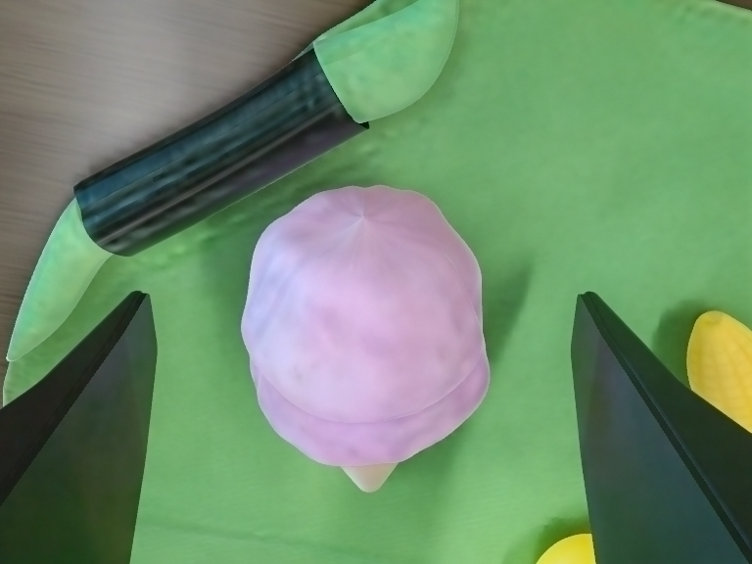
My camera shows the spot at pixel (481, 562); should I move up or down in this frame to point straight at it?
Down
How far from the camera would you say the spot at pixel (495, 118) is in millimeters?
~124 mm
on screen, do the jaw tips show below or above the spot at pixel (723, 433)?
Above
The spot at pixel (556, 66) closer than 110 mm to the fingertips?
Yes
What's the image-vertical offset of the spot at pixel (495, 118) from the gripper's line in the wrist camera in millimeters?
32 mm up
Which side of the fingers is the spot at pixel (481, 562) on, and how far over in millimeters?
29 mm to the right
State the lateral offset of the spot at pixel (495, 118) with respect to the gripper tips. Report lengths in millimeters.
22 mm to the right
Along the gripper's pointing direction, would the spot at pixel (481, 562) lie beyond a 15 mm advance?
Yes
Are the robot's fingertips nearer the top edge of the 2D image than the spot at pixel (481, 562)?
Yes
